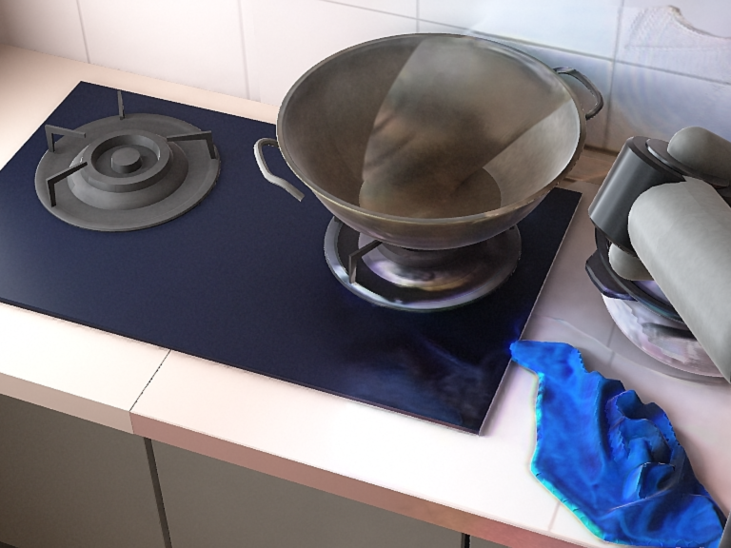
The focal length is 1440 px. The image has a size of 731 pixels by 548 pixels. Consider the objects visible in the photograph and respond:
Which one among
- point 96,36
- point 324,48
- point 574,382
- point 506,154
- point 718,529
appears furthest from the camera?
point 96,36

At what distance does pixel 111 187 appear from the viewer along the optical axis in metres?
1.806

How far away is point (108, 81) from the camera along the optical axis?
202.1cm

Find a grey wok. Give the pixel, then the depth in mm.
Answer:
(462,100), 1777 mm

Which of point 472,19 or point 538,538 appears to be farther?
point 472,19

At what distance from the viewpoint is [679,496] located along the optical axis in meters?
1.446

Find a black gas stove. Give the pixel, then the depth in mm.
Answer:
[197,280], 1709 mm

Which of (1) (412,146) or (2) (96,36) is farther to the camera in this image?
(2) (96,36)

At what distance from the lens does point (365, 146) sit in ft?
5.782

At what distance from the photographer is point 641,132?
1.770m

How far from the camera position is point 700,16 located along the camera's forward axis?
1633 millimetres

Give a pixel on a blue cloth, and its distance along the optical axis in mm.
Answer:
[630,449], 1499 mm

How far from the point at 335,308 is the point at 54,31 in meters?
0.676

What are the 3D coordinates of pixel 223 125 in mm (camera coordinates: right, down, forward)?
(-190, -199, 1926)

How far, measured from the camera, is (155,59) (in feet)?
6.589

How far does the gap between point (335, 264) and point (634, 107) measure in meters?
0.411

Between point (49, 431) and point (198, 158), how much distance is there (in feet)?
1.486

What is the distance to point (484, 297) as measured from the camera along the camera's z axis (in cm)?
167.4

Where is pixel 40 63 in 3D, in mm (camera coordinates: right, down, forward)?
(-464, -301, 2056)

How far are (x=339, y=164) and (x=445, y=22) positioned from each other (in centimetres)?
22.4
